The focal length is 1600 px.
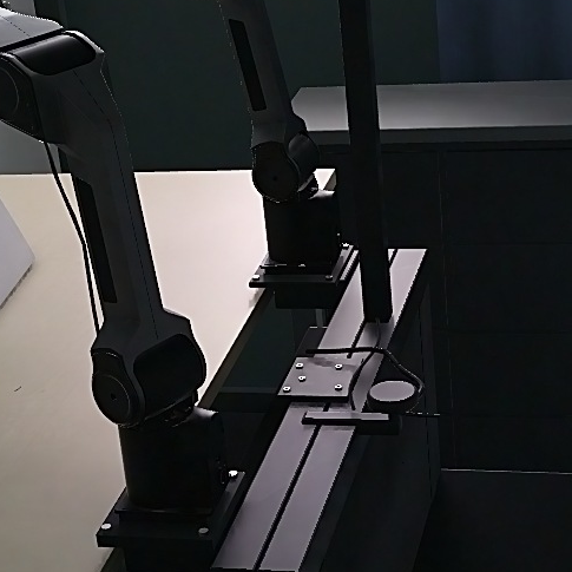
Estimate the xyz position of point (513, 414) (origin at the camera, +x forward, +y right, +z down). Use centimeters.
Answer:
(282.7, 40.4, 22.8)

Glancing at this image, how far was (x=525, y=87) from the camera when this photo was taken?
2.774 metres

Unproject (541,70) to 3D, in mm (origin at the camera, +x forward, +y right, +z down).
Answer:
(2853, 456, -384)

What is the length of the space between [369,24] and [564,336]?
43.59 inches

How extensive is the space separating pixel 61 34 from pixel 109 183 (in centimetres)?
15.4

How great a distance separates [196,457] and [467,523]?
2.411ft

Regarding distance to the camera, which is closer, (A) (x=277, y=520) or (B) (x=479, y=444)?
(A) (x=277, y=520)

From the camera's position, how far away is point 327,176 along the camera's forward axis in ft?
7.895

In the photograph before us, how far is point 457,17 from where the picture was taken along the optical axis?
2834 millimetres

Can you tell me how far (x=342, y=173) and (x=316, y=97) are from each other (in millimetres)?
206

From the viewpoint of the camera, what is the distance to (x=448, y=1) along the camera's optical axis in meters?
2.819

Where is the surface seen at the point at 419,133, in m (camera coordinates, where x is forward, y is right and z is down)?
(2.623, 0.218, -0.249)

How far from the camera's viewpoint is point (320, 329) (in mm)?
2163

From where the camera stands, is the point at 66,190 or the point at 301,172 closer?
the point at 301,172

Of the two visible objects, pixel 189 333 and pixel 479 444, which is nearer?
pixel 189 333

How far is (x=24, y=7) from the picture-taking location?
9.991 ft

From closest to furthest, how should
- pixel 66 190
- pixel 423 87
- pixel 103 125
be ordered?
1. pixel 103 125
2. pixel 66 190
3. pixel 423 87

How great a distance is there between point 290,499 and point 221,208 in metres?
0.858

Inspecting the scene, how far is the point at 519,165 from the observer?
262.7 cm

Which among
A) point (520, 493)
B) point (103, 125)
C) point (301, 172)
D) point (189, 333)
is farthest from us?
point (520, 493)

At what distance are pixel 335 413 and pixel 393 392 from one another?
0.242 ft

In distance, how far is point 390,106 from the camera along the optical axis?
108.13 inches

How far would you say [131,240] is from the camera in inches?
55.06
